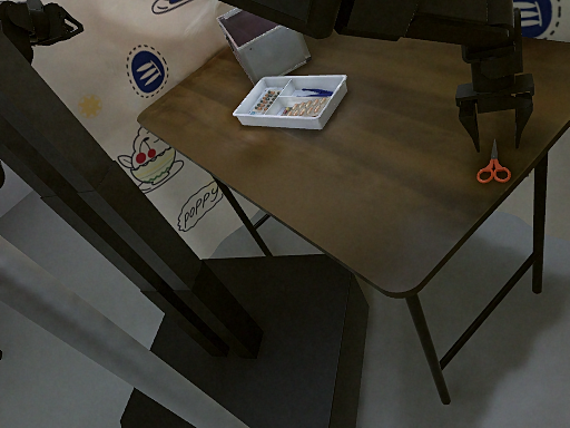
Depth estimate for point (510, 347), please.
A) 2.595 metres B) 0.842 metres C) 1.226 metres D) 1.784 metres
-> C
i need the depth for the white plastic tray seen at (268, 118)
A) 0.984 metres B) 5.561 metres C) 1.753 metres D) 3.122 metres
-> A
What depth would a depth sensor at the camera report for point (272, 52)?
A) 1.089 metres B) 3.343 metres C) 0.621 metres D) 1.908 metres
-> A
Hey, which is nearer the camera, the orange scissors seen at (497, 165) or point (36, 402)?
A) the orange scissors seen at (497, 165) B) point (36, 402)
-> A
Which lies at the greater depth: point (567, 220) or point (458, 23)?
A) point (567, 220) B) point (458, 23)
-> A
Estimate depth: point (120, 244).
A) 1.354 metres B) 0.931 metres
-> B
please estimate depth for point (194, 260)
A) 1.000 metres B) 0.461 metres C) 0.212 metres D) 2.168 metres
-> A
